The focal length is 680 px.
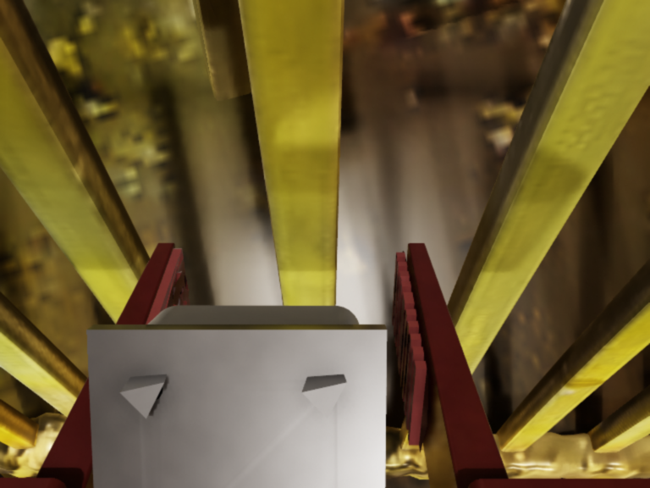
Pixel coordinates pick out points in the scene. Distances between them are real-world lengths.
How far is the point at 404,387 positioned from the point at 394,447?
279 mm

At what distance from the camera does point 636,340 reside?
246 millimetres

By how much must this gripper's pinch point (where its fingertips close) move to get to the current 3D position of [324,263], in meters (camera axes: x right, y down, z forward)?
(0.008, -0.004, 0.022)

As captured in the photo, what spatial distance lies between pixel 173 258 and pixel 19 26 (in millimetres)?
57

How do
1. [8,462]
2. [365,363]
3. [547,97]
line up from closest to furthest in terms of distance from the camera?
[365,363] → [547,97] → [8,462]

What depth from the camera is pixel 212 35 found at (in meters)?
0.361

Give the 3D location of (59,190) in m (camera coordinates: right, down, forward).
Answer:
(-0.061, -0.012, 0.155)

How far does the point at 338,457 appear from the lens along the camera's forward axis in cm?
6.2

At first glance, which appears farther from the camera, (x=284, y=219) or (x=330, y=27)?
(x=284, y=219)

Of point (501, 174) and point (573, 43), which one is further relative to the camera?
point (501, 174)

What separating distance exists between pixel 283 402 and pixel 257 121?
0.266 ft

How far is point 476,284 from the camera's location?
0.650ft

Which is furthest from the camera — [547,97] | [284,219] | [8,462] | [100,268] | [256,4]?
[8,462]

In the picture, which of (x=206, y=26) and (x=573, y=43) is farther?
(x=206, y=26)

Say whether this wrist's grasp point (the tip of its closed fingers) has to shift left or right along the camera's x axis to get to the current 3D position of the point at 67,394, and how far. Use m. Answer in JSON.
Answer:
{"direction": "left", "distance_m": 0.106}

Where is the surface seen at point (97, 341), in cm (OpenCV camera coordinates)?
(-2.0, 0.9, 6.1)

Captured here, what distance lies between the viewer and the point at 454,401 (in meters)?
0.115

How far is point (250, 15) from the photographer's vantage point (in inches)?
4.27

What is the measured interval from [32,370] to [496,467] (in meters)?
0.222

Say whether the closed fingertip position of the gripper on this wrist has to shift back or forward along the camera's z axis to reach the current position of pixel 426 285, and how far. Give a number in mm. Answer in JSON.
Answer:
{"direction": "back", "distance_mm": 20}

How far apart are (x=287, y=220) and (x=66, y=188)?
2.02 inches

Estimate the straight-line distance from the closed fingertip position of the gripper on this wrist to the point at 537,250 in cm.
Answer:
6.6

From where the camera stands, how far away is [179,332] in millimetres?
61

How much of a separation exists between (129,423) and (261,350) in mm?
14

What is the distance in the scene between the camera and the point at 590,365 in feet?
0.889

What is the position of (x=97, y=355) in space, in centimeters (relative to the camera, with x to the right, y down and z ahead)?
(-2.1, 1.0, 6.1)

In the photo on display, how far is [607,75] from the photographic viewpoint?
0.396 ft
